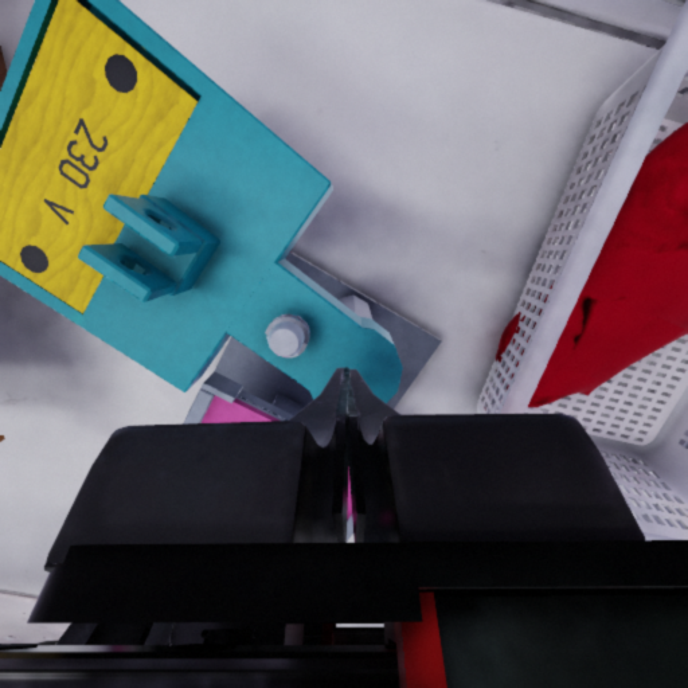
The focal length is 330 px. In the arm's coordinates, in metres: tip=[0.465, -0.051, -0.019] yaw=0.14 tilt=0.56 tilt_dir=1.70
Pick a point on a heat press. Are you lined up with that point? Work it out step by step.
Heat press: pixel (195, 230)
Where the gripper would land: (347, 342)
Gap right in the image ≈ -0.063 m
Gap up in the image ≈ 0.057 m
Image right, in the arm's axes = (cos(yaw), sin(yaw)) = (cos(0.14), sin(0.14)) = (0.990, 0.140)
Image up, in the arm's axes = (-sin(yaw), cos(yaw)) = (-0.140, 0.990)
Move = gap right · image right + gap up · image up = -0.063 · (0.990, 0.140) + 0.057 · (-0.140, 0.990) = (-0.070, 0.048) m
Target = tip + move = (0.465, -0.051) + (-0.070, 0.048) = (0.395, -0.003) m
Length of the move = √((-0.070)² + 0.048²) = 0.085 m
Lined up (within 0.02 m)? 0.085 ≥ 0.02, so no
